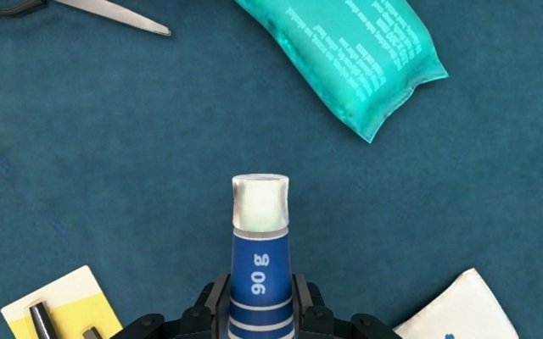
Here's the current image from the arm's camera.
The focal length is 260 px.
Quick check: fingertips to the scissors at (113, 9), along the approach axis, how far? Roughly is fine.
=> ~9 cm
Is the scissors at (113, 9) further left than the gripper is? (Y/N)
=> Y
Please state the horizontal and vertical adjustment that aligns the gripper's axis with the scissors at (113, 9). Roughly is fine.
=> left: 13 cm, up: 21 cm
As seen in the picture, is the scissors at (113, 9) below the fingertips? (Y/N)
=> N
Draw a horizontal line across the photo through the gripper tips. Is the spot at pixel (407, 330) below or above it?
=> below
